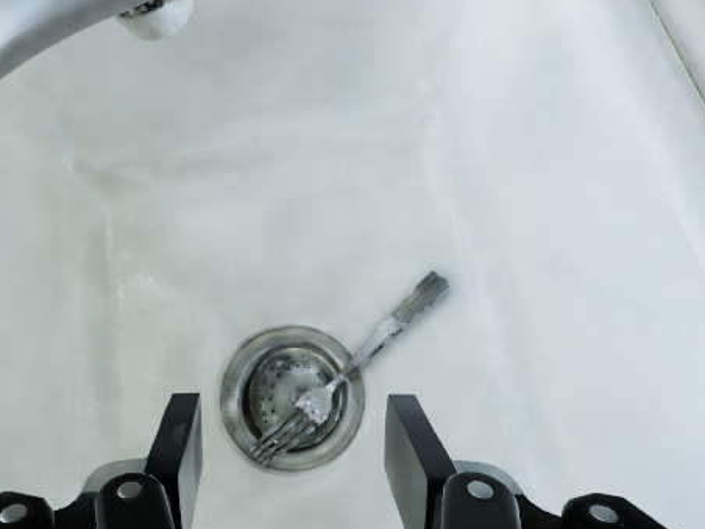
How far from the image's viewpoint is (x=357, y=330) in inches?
18.68

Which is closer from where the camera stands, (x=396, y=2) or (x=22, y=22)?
(x=22, y=22)

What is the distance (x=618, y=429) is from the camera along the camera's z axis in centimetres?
35.5

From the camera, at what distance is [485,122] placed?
18.51 inches

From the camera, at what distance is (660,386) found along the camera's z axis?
315 millimetres

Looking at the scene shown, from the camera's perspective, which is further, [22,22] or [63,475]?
[63,475]

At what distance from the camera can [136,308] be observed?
0.47 metres

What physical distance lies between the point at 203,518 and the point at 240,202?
0.26m

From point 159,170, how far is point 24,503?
46.3cm

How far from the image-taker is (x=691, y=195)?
0.29 metres

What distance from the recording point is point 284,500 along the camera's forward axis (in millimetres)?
418

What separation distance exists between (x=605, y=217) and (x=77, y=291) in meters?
0.39

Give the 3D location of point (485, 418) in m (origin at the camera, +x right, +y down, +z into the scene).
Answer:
(0.092, 0.115, 0.447)

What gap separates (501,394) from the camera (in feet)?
1.48

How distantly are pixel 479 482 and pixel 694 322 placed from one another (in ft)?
0.72

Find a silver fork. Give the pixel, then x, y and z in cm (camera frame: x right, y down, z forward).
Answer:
(414, 306), at (4.3, 3.4, 47.6)

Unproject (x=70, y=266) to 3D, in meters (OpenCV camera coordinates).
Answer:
(-0.244, 0.002, 0.462)
